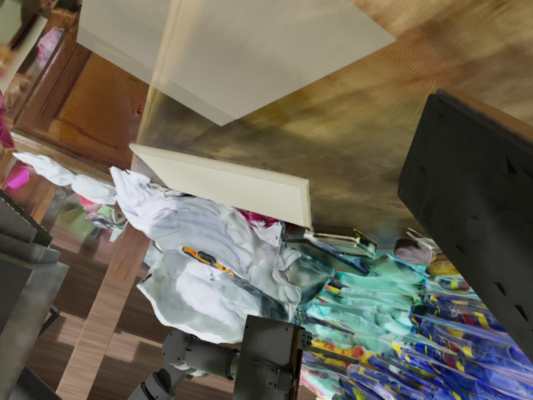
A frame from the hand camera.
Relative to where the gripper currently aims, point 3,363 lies 18.3 centimetres left and 29.5 centimetres down.
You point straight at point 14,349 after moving 18.7 centimetres left and 31.0 centimetres down.
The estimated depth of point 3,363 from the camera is 35.2 centimetres.
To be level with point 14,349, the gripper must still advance 18.0 centimetres.
